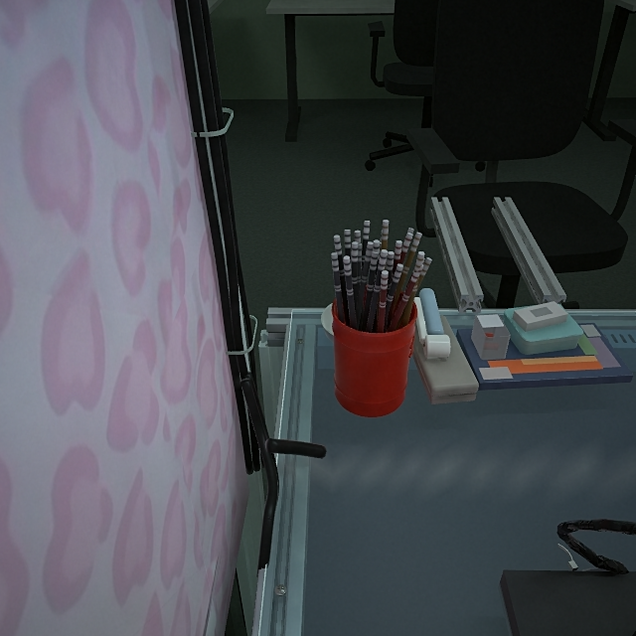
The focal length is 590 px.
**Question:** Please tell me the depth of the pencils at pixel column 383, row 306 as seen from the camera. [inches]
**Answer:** Roughly 21.7in.

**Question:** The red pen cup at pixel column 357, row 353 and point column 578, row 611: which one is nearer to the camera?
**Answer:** Point column 578, row 611.

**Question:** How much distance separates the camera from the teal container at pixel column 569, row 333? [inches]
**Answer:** Roughly 27.5in.

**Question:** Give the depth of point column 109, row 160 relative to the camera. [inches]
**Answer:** Roughly 10.7in.

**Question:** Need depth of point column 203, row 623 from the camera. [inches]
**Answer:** Roughly 18.0in.

